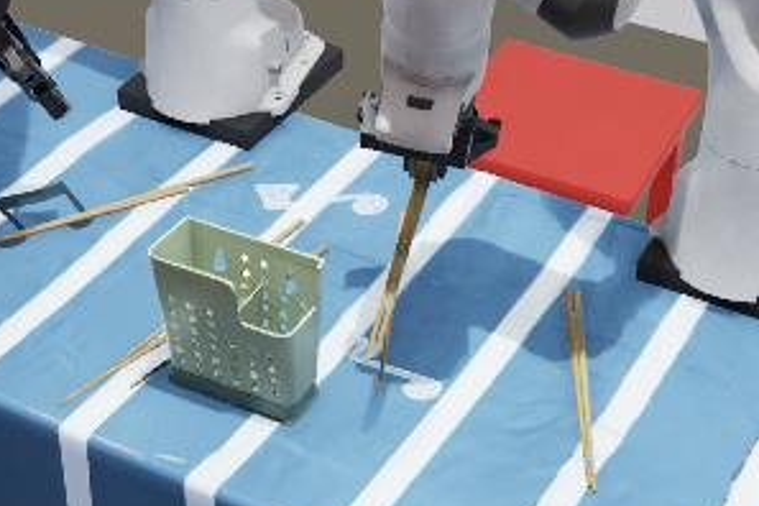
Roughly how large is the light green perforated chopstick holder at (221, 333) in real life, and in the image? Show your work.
Physical size ≈ 14.7 cm
Edge pixels: (156, 285), (319, 337)
Size in pixels = sqrt((319 - 156)^2 + (337 - 285)^2) = 171 px
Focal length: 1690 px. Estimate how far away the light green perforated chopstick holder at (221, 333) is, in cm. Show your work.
Distance = focal length * physical size / size in pixels = 1690 * 14.7 / 171 = 145.3 cm
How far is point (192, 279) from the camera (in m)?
1.425
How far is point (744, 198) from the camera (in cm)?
155.3
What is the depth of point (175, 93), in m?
1.812
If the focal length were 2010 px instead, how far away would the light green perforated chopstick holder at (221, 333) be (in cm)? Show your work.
Distance = focal length * physical size / size in pixels = 2010 * 14.7 / 171 = 172.8 cm
